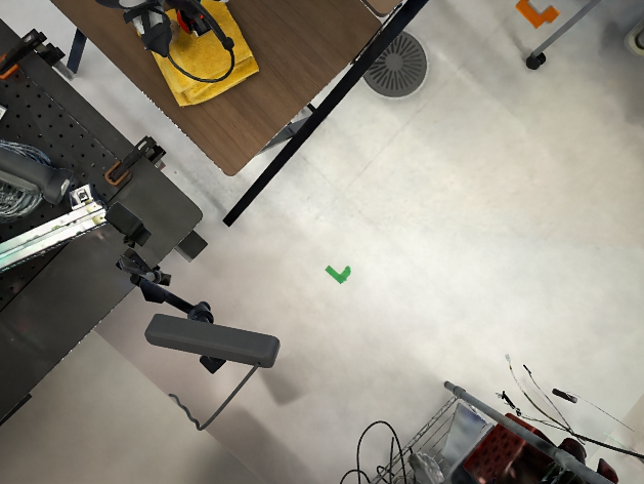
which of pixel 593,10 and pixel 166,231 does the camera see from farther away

Pixel 593,10.

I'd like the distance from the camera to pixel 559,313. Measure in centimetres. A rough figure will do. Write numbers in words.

One hundred ninety-nine centimetres.

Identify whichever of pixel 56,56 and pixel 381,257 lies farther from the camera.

Pixel 381,257.

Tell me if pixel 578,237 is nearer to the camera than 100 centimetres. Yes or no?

No.

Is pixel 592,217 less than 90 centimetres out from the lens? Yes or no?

No.

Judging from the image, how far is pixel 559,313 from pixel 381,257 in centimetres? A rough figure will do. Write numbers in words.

Sixty-six centimetres.

